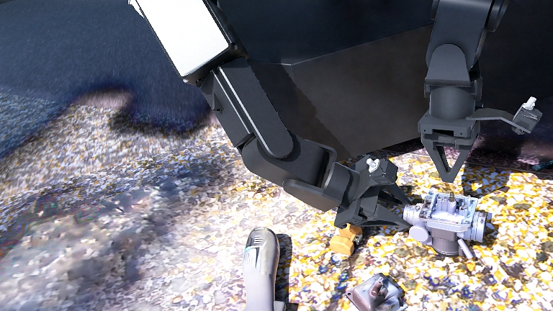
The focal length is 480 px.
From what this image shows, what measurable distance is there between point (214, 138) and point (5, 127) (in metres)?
0.679

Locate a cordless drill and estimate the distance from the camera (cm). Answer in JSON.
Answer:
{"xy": [257, 263], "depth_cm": 69.1}

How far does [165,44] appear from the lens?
62.1cm

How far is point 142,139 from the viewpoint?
1.140 metres

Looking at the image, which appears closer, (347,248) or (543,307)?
(543,307)

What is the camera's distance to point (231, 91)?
631 millimetres

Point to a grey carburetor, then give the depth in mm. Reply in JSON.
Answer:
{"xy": [439, 228], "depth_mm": 657}

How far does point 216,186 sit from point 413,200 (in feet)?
1.227

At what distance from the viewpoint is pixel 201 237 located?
2.718 feet

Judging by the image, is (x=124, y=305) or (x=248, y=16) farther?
(x=248, y=16)

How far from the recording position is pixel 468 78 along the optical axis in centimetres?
58.0

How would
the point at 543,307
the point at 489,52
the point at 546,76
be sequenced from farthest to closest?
the point at 546,76, the point at 489,52, the point at 543,307

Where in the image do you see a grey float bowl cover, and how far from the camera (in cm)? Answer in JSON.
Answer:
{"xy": [364, 296], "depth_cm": 63.9}

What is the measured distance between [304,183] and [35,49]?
163.7cm

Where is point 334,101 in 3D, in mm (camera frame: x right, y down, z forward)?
(95, -89, 785)

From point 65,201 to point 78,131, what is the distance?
30.6cm

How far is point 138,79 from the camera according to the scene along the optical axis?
1439 mm

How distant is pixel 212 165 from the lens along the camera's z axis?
100.0 centimetres

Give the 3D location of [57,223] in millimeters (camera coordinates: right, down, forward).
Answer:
(-427, 133, 934)

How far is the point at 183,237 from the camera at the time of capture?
83.8 centimetres
